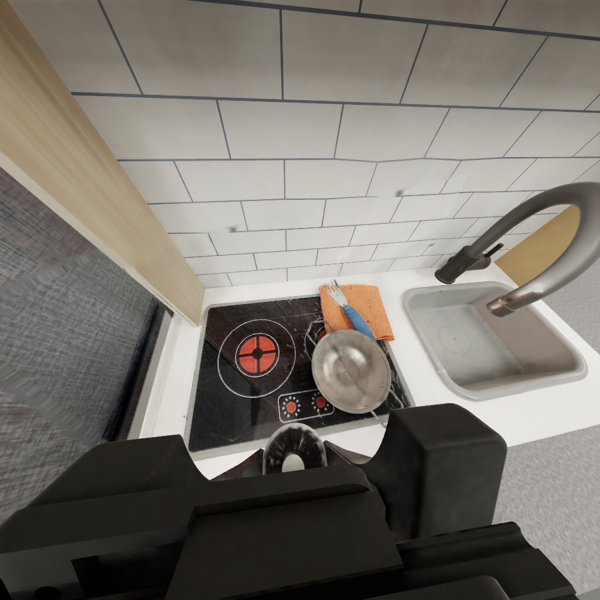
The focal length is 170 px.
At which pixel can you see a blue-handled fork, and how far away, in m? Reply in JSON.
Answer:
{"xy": [338, 298], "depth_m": 0.291}

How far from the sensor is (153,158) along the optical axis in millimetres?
152

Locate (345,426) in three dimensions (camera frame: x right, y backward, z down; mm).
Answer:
(53, -204, 149)

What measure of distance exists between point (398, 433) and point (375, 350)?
0.679 ft

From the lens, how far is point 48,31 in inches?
3.92

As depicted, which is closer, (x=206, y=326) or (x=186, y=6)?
(x=186, y=6)

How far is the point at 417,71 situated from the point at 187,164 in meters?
0.202

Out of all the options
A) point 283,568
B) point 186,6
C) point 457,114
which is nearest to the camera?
point 283,568

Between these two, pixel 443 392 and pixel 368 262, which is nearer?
pixel 443 392

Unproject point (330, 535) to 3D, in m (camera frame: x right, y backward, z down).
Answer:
(0.004, -0.024, 0.033)

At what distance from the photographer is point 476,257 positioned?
0.931 feet

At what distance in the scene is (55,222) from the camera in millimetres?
205

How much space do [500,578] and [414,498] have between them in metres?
0.016

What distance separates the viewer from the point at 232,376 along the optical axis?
22.8 cm

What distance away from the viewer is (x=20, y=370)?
0.165 m

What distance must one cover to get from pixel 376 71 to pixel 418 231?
201 millimetres

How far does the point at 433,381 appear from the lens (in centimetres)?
24.0

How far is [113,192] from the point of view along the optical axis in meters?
0.144

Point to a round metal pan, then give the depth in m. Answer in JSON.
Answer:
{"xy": [362, 372], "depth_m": 0.236}
